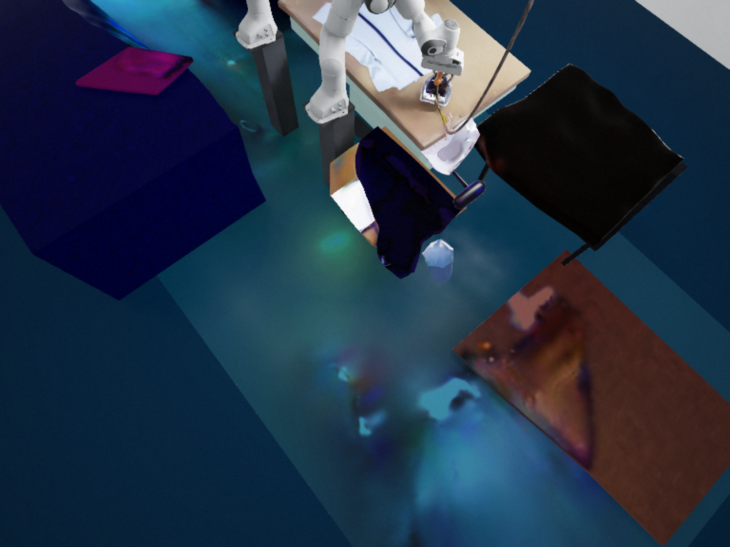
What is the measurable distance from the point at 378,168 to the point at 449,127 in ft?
1.39

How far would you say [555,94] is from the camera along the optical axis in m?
2.30

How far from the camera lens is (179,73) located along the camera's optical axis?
221.8 cm

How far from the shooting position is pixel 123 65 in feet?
7.28

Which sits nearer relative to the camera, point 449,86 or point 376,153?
point 449,86

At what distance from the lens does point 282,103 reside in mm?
2754

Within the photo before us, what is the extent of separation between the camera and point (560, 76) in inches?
92.53

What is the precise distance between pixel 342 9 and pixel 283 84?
1.08m

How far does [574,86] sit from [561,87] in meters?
0.08

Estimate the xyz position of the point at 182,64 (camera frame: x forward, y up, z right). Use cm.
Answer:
(223.3, 108.9, -94.5)

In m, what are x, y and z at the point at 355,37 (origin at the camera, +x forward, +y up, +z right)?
(2.329, 1.280, -0.049)

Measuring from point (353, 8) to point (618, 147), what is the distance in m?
1.51

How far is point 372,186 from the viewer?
7.491 ft

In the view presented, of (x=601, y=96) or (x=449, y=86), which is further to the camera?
(x=601, y=96)

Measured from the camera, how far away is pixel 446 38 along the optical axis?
186.1cm

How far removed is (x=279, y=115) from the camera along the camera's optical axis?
9.251 ft

